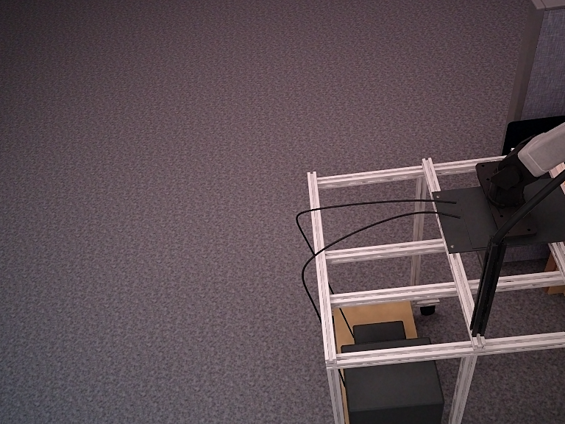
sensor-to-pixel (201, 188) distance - 2.26 meters
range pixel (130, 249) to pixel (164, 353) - 0.45 meters
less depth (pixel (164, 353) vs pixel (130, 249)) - pixel (164, 353)
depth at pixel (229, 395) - 1.70 meters
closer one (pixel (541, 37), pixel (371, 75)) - pixel (541, 37)
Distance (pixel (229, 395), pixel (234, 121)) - 1.20 meters
